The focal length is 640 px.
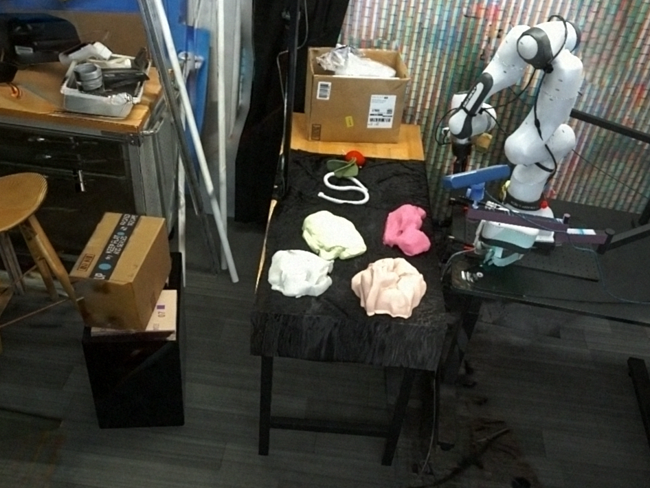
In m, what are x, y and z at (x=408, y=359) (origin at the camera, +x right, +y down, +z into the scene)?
(0.267, 0.367, 2.066)

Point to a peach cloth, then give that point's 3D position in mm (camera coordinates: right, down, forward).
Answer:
(387, 281), at (194, 115, 1978)

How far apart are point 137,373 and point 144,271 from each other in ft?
1.43

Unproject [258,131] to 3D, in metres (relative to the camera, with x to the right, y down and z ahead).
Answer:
(-0.325, -0.546, 3.105)

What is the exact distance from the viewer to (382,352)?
204.9 cm

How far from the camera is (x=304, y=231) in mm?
2213

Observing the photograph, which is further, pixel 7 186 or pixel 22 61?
pixel 22 61

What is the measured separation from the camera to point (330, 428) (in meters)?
2.44

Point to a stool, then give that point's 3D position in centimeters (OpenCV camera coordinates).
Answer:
[20, 192], at (-114.2, -19.6, 243.9)

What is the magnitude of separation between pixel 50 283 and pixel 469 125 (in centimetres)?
200.9

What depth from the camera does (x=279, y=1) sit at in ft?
8.71

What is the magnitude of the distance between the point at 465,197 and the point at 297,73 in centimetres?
102.0

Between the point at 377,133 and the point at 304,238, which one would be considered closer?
the point at 304,238

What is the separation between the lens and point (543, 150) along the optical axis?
197.7 cm

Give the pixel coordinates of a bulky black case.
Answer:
(58, 34)

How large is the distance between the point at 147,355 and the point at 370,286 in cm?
89.4

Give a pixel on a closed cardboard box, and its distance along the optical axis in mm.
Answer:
(140, 269), 2161 mm

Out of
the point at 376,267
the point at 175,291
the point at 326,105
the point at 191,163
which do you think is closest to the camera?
the point at 376,267

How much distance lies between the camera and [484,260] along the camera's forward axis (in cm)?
216.1

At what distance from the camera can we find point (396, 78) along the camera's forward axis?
251.8 cm

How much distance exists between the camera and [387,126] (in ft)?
8.74
